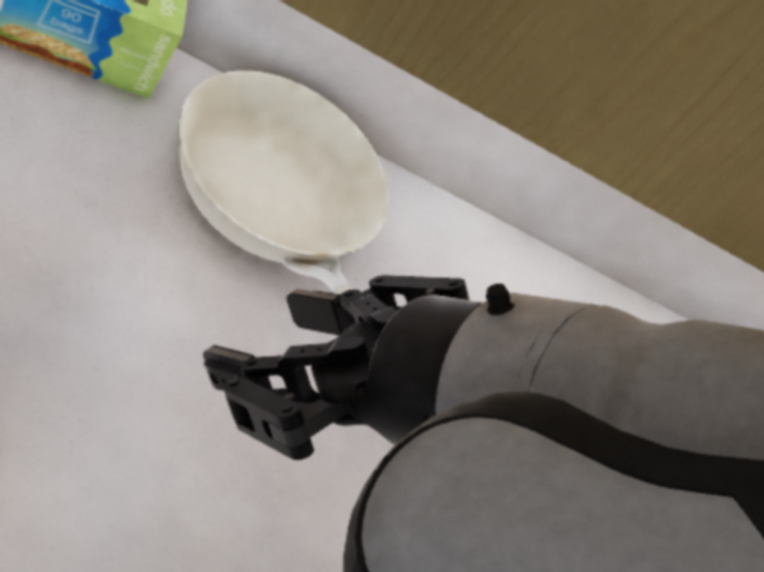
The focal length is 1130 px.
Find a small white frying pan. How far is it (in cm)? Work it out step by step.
Position in the image: (245, 166)
Edges: (179, 122), (384, 220)
Size in pixels = sqrt((384 - 179)^2 + (220 - 122)^2) = 227 px
True size ≈ 16.6 cm
Distance from the camera = focal length * true size / size in pixels = 1130 * 16.6 / 227 = 82.6 cm
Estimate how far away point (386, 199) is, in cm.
84.9
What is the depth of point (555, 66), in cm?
43.7
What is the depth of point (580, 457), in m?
0.322
